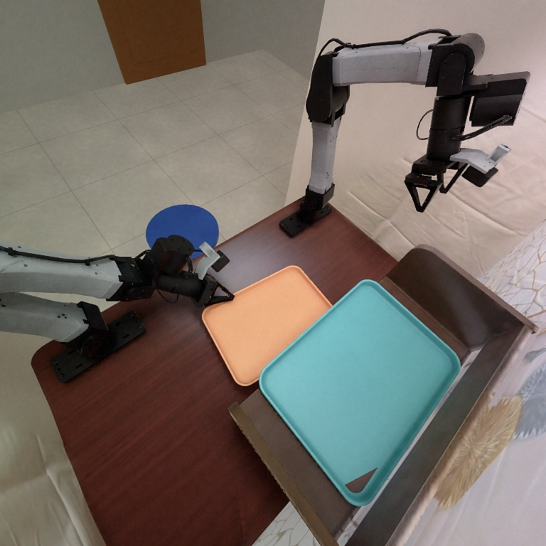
- Hey, which is nearer the camera, the dark brown storage rack at <440, 303> or the surface at <325, 176>? Use a full sentence.
- Comparing the dark brown storage rack at <440, 303> with the surface at <325, 176>, the nearer to the camera is the dark brown storage rack at <440, 303>.
- i need the depth for the teal tray at <366, 401>
Use a full sentence.
- The image puts the teal tray at <366, 401> at a depth of 41.4cm.
- Could you estimate how far the surface at <350, 356> is from the camera? Use a full sentence.
- The camera sees the surface at <350, 356> at a depth of 44.6cm.
- the surface at <301, 477> or the surface at <466, 324> nearer to camera
Use a full sentence.
- The nearer to the camera, of the surface at <301, 477> and the surface at <466, 324>, is the surface at <301, 477>.
- In this picture, how far from the camera is the surface at <11, 259>? Use a full sentence.
- The surface at <11, 259> appears at a camera distance of 33.4cm.
- What distance separates the surface at <58, 358> from the camera? Use a full sentence.
- Along the camera's viewing axis, the surface at <58, 358> is 60.9cm out.
- The surface at <253, 370> — depth? Use a full sentence.
- In camera coordinates, the surface at <253, 370> has a depth of 58.3cm.
